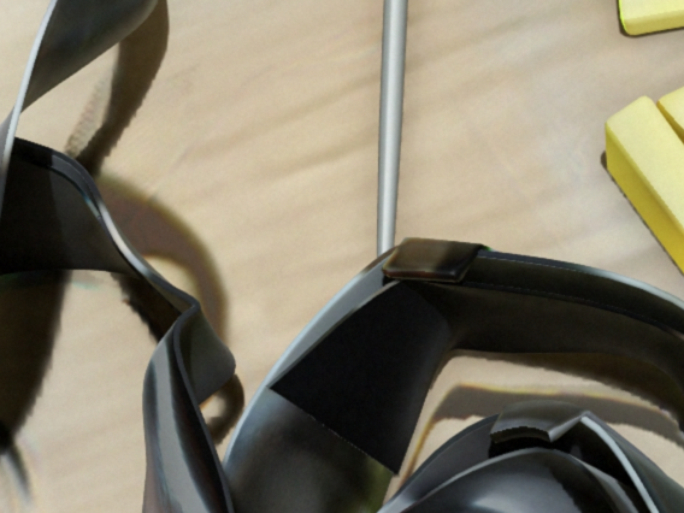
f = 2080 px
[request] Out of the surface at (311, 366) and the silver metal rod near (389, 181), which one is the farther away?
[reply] the silver metal rod near (389, 181)
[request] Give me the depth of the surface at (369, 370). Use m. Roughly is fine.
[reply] about 0.45 m
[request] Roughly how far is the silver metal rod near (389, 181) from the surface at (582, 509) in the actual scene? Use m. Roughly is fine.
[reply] about 0.11 m
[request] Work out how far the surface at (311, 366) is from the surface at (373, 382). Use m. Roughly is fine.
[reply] about 0.02 m
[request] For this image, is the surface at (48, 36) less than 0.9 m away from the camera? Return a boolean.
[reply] true
